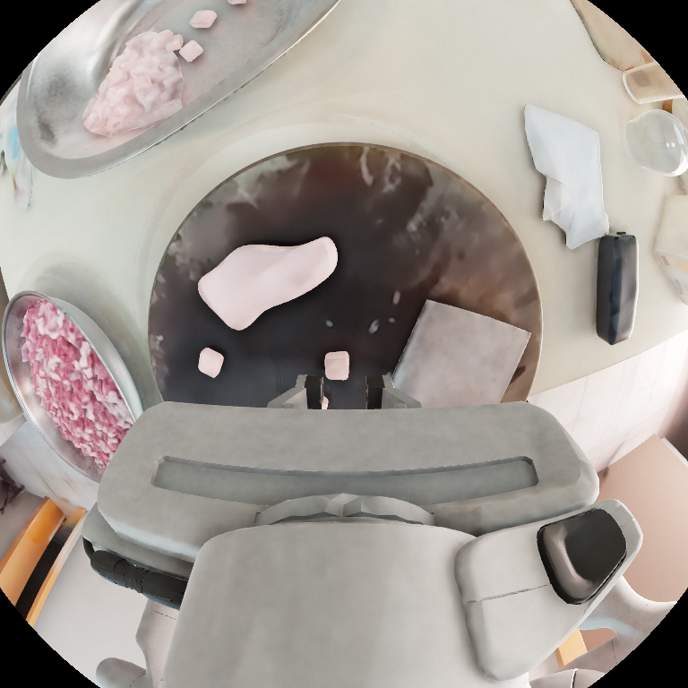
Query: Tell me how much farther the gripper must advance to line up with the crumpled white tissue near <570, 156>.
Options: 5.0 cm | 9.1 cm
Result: 5.0 cm
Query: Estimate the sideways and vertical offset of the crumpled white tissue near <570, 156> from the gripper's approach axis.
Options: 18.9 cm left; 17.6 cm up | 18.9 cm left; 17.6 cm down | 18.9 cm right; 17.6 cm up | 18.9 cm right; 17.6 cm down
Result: 18.9 cm right; 17.6 cm up
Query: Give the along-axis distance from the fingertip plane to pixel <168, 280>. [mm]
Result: 21 mm
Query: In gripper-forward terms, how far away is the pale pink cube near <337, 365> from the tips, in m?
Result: 0.011 m
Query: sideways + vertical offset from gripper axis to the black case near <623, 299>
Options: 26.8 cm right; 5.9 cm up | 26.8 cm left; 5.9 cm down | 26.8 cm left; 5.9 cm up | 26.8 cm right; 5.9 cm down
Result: 26.8 cm right; 5.9 cm up
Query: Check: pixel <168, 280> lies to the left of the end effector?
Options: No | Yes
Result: Yes
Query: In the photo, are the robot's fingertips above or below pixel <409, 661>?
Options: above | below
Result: above
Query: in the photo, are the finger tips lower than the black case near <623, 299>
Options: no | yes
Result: yes
